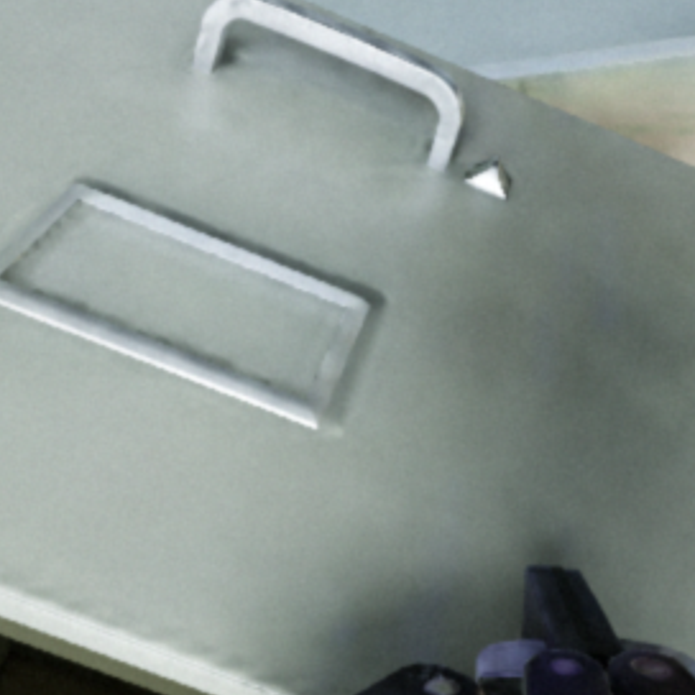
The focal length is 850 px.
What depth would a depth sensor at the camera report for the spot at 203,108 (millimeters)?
288 mm
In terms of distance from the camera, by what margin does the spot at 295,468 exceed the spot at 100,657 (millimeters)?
31 mm
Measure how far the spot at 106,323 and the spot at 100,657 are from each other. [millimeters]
77 mm
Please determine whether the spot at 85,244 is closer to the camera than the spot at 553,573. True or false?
False
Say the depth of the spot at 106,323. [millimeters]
199 mm
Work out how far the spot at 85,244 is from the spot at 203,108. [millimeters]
86 mm
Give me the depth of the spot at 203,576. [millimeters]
159 mm
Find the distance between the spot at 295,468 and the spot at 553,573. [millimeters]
60 mm
